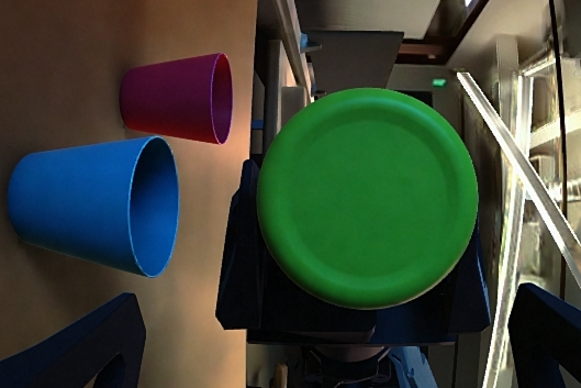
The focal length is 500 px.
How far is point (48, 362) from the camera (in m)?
0.068
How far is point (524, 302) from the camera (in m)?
0.101
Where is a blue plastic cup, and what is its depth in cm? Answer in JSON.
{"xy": [100, 213], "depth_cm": 22.6}
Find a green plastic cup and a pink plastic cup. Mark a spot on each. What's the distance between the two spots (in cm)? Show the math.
Green plastic cup: at (365, 195), depth ≈ 11.8 cm
Pink plastic cup: at (203, 84), depth ≈ 37.8 cm
Difference in the image plane ≈ 11.4 cm
Depth difference = 37.8 - 11.8 = 26.0 cm
Total distance = sqrt(difference in the image plane^2 + depth difference^2) = sqrt(11.4^2 + 26.0^2) = 28.4 cm
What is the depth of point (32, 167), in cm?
24.4
